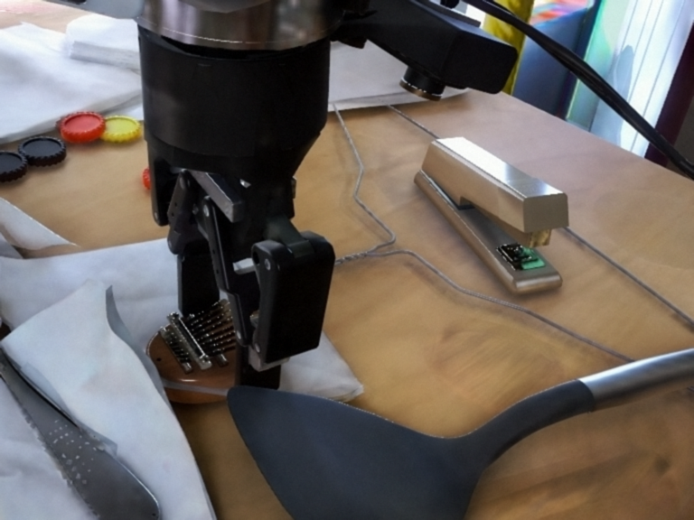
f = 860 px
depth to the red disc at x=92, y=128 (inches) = 24.5
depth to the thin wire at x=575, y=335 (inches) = 19.7
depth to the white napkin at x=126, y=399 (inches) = 15.6
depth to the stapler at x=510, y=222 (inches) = 20.7
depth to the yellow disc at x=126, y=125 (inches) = 25.2
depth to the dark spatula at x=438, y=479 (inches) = 15.7
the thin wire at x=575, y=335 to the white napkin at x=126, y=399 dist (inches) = 10.1
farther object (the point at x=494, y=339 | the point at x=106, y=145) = point at x=106, y=145
